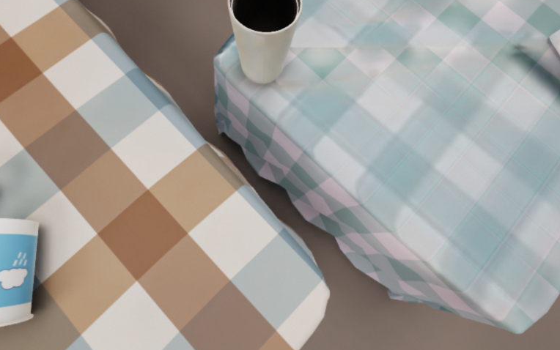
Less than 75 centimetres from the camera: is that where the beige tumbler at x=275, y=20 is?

yes

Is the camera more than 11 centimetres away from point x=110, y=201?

yes

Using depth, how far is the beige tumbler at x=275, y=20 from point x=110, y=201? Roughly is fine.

29 centimetres

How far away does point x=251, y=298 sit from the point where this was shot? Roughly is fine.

28 centimetres

